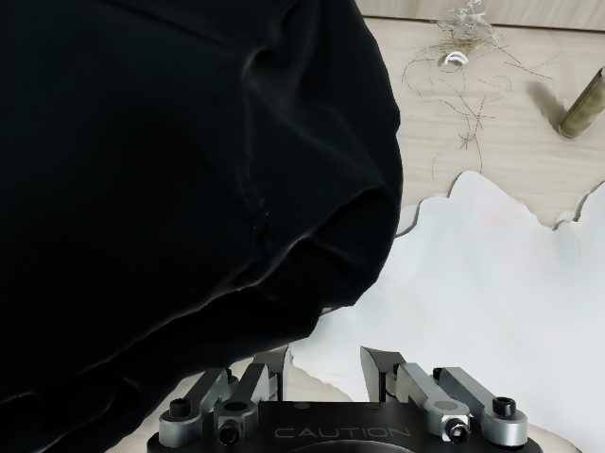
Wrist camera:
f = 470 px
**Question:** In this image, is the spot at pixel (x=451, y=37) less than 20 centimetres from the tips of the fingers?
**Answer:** No.

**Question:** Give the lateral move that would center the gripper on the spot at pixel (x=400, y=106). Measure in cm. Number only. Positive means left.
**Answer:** -6.3

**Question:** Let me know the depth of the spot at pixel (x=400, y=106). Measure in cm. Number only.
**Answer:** 36.4

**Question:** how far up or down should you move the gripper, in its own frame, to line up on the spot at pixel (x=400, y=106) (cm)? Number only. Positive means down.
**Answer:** -15.2

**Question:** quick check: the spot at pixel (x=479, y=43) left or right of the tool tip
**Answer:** right

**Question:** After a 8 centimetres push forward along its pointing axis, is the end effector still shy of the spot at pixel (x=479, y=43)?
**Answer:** Yes.

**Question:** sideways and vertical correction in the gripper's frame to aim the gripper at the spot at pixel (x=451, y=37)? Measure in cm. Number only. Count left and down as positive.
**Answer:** -11.2, -21.7

